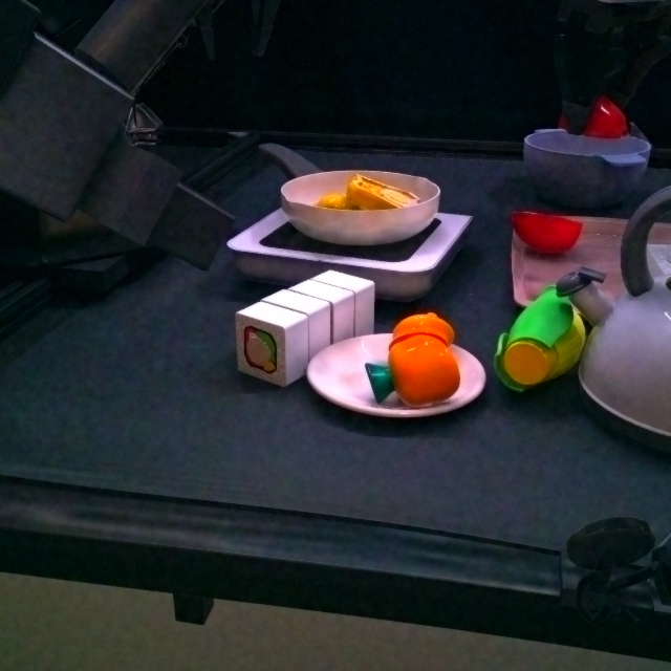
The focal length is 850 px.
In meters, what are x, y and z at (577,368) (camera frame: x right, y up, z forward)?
(0.144, -0.020, 0.505)

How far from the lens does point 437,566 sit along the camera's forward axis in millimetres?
344

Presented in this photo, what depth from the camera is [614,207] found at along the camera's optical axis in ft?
2.694

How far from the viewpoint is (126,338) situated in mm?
543

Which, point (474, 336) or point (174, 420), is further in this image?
point (474, 336)

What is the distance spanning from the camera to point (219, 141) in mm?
1066

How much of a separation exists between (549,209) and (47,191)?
61.6 centimetres

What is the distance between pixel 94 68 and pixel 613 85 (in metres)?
0.551

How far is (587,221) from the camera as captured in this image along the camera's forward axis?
28.86 inches

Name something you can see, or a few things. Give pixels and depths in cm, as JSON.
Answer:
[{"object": "grey bowl", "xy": [615, 175], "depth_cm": 78.0}, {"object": "toy kettle", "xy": [640, 367], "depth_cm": 41.4}, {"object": "white pan", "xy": [390, 223], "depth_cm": 57.8}, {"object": "red tomato", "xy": [606, 113], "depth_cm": 68.7}]

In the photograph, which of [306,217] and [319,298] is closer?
[319,298]

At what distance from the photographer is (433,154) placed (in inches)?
39.81

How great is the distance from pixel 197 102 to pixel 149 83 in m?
0.066

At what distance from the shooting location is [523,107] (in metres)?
0.991

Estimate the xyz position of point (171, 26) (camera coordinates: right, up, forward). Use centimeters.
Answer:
(-5.7, 10.7, 29.4)

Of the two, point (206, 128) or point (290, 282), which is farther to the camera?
point (206, 128)

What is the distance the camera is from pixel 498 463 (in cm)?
41.1

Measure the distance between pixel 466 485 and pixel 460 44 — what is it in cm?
71.5
